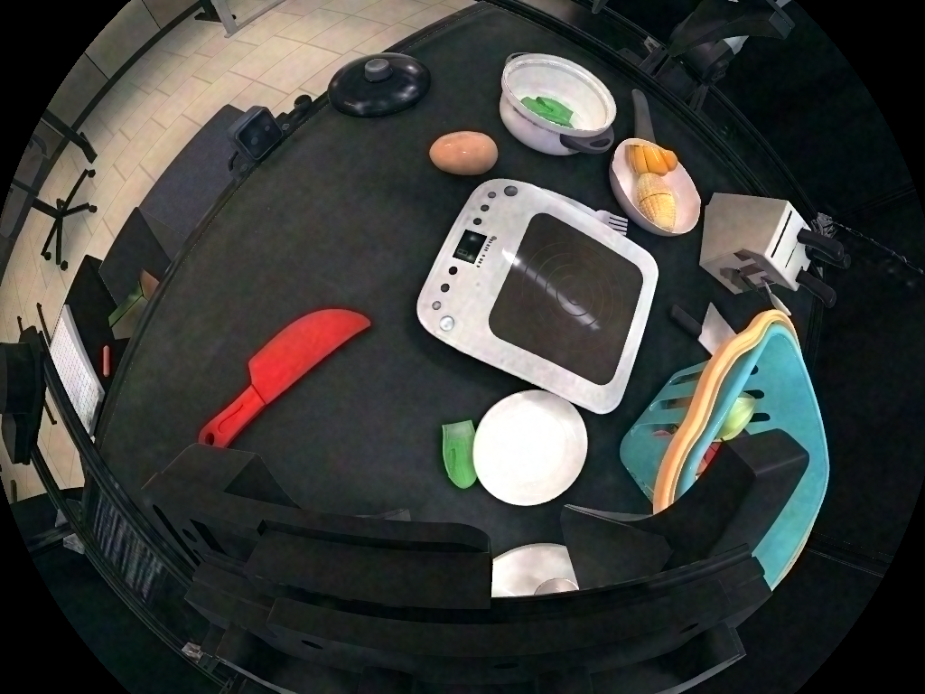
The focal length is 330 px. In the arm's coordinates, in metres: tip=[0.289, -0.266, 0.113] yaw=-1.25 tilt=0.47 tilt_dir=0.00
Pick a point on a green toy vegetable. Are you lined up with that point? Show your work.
Green toy vegetable: pixel (453, 443)
Spot straight below the gripper: (460, 457)
Offset right in the picture ~ -0.005 m
Offset up in the picture ~ 0.013 m
Picture right, in the arm's axes = (cos(yaw), sin(yaw)) = (cos(-1.25), sin(-1.25)) = (0.315, -0.949)
Picture up, in the arm's axes = (-sin(yaw), cos(yaw)) = (0.949, 0.315)
Move = offset right * picture right + offset up * picture up = -0.005 * (0.315, -0.949) + 0.013 * (0.949, 0.315) = (0.011, 0.009) m
Goal = tip + move = (0.289, -0.266) + (0.011, 0.009) = (0.300, -0.257) m
Length of the move = sqrt(0.011**2 + 0.009**2) = 0.014 m
Lined up (within 0.02 m)? 0.014 < 0.02, so yes
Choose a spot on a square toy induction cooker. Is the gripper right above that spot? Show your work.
Square toy induction cooker: pixel (572, 323)
Spot straight below the gripper: (460, 457)
Offset right in the picture ~ 0.085 m
Offset up in the picture ~ 0.104 m
Picture right, in the arm's axes = (cos(yaw), sin(yaw)) = (cos(-1.25), sin(-1.25)) = (0.315, -0.949)
Picture up, in the arm's axes = (-sin(yaw), cos(yaw)) = (0.949, 0.315)
Move = offset right * picture right + offset up * picture up = 0.085 * (0.315, -0.949) + 0.104 * (0.949, 0.315) = (0.125, -0.048) m
Goal = tip + move = (0.289, -0.266) + (0.125, -0.048) = (0.414, -0.314) m
Length of the move = sqrt(0.125**2 + (-0.048)**2) = 0.134 m
Lined up (within 0.02 m)? 0.134 >= 0.02, so no
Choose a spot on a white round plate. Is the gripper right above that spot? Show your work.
White round plate: pixel (508, 453)
Spot straight below the gripper: (460, 457)
Offset right in the picture ~ 0.040 m
Offset up in the picture ~ 0.002 m
Picture right, in the arm's axes = (cos(yaw), sin(yaw)) = (cos(-1.25), sin(-1.25)) = (0.315, -0.949)
Picture up, in the arm's axes = (-sin(yaw), cos(yaw)) = (0.949, 0.315)
Move = offset right * picture right + offset up * picture up = 0.040 * (0.315, -0.949) + 0.002 * (0.949, 0.315) = (0.014, -0.037) m
Goal = tip + move = (0.289, -0.266) + (0.014, -0.037) = (0.303, -0.303) m
Length of the move = sqrt(0.014**2 + (-0.037)**2) = 0.040 m
Lined up (within 0.02 m)? 0.040 >= 0.02, so no
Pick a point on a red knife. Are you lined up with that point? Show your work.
Red knife: pixel (313, 335)
Spot straight below the gripper: (460, 457)
Offset right in the picture ~ -0.118 m
Offset up in the picture ~ 0.100 m
Picture right, in the arm's axes = (cos(yaw), sin(yaw)) = (cos(-1.25), sin(-1.25)) = (0.315, -0.949)
Picture up, in the arm's axes = (-sin(yaw), cos(yaw)) = (0.949, 0.315)
Move = offset right * picture right + offset up * picture up = -0.118 * (0.315, -0.949) + 0.100 * (0.949, 0.315) = (0.058, 0.143) m
Goal = tip + move = (0.289, -0.266) + (0.058, 0.143) = (0.347, -0.123) m
Length of the move = sqrt(0.058**2 + 0.143**2) = 0.154 m
Lined up (within 0.02 m)? 0.154 >= 0.02, so no
